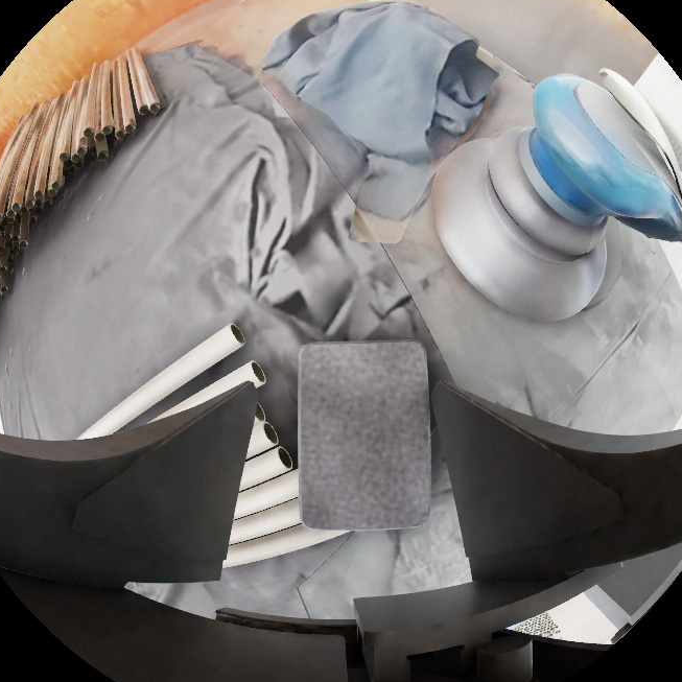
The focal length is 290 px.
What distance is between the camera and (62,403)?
6.40 inches

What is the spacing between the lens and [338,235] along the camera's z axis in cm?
14.7

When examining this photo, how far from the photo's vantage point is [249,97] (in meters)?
0.17

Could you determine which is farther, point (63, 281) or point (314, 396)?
point (63, 281)

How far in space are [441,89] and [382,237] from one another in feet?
0.38

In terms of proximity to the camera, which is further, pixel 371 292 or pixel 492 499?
pixel 371 292

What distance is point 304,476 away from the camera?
0.389ft

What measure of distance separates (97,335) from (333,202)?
0.630 feet

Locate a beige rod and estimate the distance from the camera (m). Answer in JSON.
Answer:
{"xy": [267, 490], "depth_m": 0.125}

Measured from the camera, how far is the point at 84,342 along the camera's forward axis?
0.16 metres

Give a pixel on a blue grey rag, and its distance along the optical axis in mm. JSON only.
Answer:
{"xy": [424, 99], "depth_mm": 133}

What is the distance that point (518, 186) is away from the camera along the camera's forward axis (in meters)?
0.10

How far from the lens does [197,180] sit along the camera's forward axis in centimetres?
16.3

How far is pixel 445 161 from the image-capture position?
0.14 metres

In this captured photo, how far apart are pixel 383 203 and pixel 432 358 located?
8.8cm

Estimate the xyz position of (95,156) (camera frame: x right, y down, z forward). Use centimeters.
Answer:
(-27.5, -20.1, 19.1)

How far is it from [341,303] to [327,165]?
88mm

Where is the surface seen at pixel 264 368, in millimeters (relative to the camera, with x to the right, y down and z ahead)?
(-39, 14, 144)
